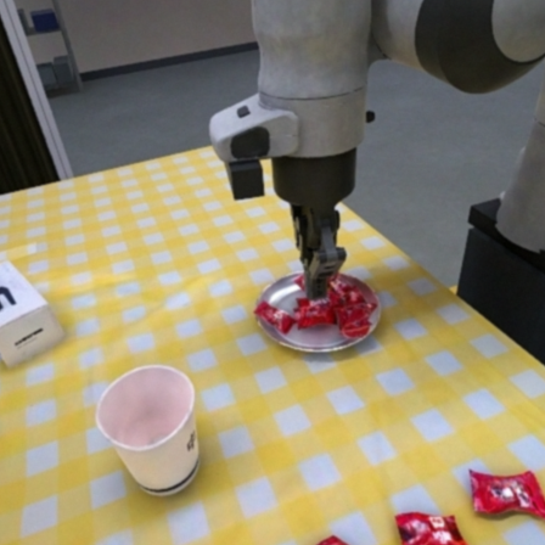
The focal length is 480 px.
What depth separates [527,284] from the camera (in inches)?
23.52

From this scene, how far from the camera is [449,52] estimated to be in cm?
30.0

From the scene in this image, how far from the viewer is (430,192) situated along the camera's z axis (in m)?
2.274

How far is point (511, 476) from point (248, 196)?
11.59 inches

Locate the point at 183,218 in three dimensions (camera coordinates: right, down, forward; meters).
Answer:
(-0.142, -0.086, 0.754)

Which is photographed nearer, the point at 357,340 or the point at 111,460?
the point at 111,460

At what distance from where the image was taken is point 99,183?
2.913ft

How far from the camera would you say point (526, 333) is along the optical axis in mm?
623

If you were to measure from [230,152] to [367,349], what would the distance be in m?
0.251

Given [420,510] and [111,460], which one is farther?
[111,460]

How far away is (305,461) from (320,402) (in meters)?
0.063

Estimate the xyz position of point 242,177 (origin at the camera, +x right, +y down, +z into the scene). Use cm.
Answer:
(-2.4, -7.5, 37.6)

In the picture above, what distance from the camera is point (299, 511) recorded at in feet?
1.208

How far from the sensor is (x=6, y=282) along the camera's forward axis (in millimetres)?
551

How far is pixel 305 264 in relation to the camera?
481 mm

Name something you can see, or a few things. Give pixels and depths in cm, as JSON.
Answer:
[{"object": "metal plate", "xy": [329, 342], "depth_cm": 50.8}, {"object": "white paper cup", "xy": [144, 405], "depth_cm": 40.3}, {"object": "red wrapped candy", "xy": [301, 314], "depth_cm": 53.4}]

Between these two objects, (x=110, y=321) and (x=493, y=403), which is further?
(x=110, y=321)

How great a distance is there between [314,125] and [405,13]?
0.309 ft
